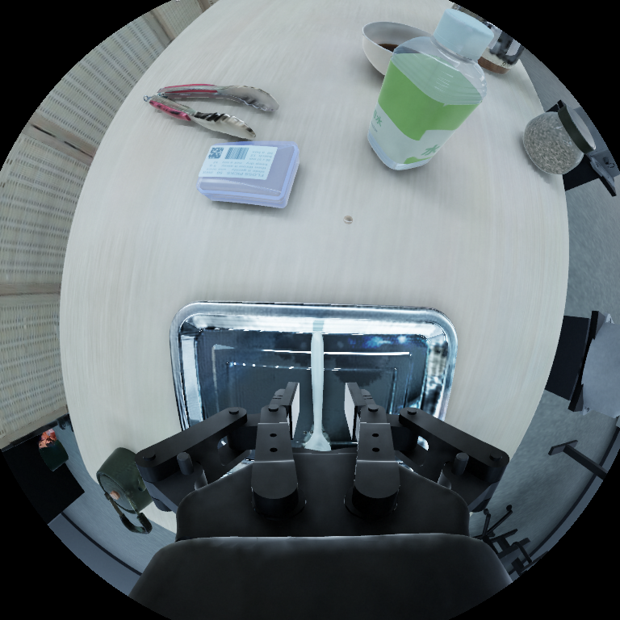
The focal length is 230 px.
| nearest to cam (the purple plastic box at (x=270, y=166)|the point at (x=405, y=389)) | the purple plastic box at (x=270, y=166) |
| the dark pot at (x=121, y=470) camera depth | 18.1 cm |
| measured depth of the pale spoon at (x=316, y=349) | 19.3 cm |
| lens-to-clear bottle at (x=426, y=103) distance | 9.1 cm |
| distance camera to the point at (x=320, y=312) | 18.0 cm |
